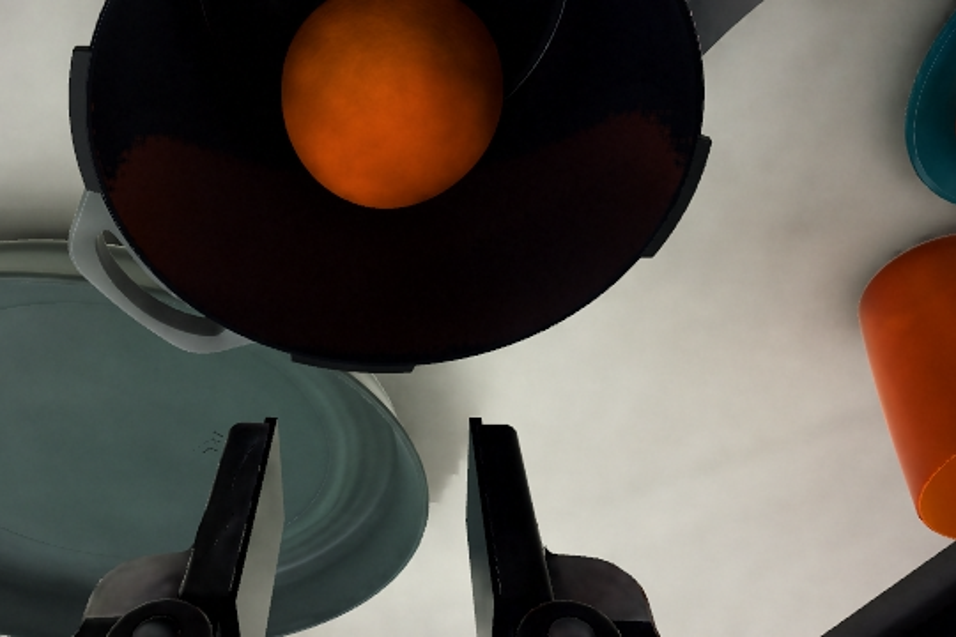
**Pixel (x=735, y=45) — how much sideways and how much up or down to line up?**
Right: 97 mm / up: 42 mm

**Would a 200 mm advance of the TCP along its approach vector fall short of pixel (x=735, y=45)? True or false?**
False

**Robot self-check: advance 270 mm in gripper direction; still short of pixel (x=254, y=38)? True or false?**
False

**Right or left: which way to slide the gripper toward pixel (x=254, y=38)?**
Left

